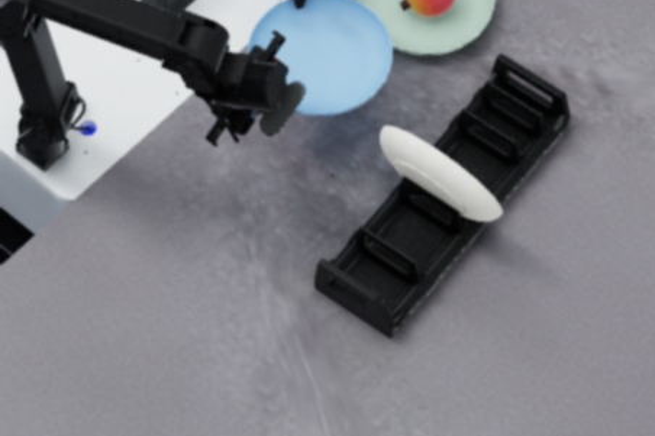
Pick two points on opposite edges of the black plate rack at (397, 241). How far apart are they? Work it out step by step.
Actual size ≈ 19.7 cm
Edges: (347, 309), (440, 198)
Size in pixels = √((440 - 347)² + (309 - 198)²) = 145 px
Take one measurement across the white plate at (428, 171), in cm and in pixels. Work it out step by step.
Actual size ≈ 19.6 cm
Edges: (379, 135), (499, 216)
Size in pixels = √((499 - 379)² + (216 - 135)²) = 145 px
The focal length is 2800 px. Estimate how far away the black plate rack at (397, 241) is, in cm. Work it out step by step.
Distance = focal length · actual size / size in pixels = 2800 · 19.7 / 145 = 380.4 cm
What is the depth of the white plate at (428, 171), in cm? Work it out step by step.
Distance = focal length · actual size / size in pixels = 2800 · 19.6 / 145 = 378.5 cm
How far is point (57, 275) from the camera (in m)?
3.84
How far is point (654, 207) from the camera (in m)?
3.94
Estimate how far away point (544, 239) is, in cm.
390.3
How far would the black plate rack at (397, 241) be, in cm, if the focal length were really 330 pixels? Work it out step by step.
Distance = focal length · actual size / size in pixels = 330 · 19.7 / 145 = 44.8 cm
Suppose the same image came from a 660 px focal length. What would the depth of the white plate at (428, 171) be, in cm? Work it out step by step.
Distance = focal length · actual size / size in pixels = 660 · 19.6 / 145 = 89.2 cm
